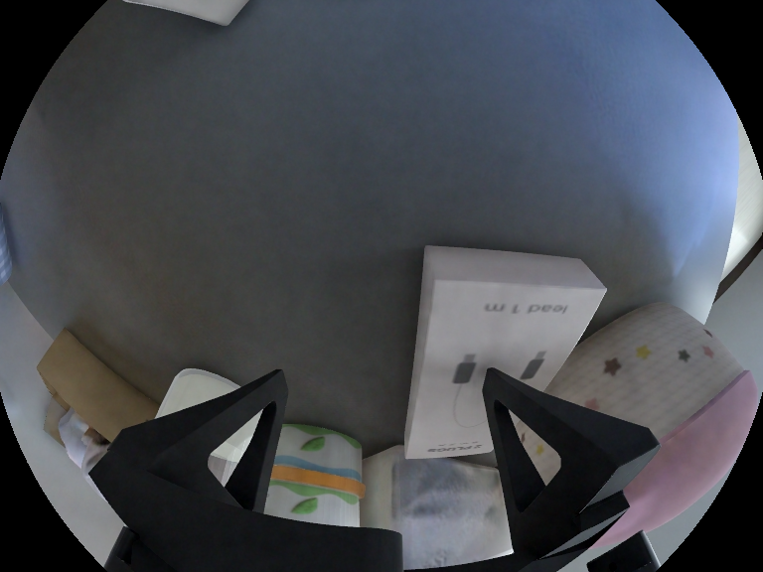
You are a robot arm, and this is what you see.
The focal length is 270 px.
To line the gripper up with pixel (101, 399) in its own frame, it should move 0.298 m to the left and 0.091 m down.
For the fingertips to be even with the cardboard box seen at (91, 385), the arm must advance 0.013 m.
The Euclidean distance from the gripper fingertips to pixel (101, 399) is 0.312 m.
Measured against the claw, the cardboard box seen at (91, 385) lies left.
